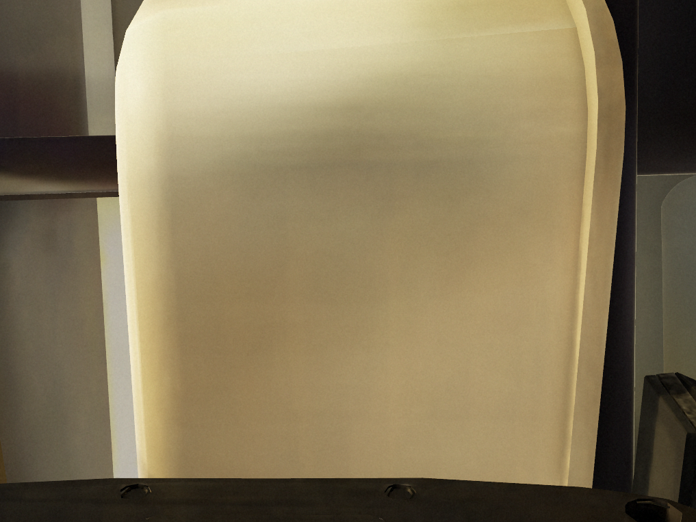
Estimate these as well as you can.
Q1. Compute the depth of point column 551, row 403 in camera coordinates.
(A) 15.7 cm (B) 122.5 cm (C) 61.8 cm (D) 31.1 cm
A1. A

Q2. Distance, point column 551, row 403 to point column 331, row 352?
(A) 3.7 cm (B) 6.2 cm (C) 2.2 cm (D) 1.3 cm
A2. A

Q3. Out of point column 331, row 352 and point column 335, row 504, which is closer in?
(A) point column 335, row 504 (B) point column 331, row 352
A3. A

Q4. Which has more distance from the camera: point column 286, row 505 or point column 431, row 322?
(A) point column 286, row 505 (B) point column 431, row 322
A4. B

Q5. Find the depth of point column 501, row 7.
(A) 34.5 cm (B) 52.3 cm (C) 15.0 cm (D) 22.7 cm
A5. C

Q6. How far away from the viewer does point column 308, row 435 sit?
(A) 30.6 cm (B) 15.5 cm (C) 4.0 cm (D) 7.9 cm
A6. B

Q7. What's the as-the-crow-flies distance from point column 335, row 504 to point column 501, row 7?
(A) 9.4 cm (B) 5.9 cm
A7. A

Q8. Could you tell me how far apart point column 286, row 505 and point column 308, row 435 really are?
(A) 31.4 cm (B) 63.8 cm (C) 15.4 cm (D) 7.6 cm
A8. D

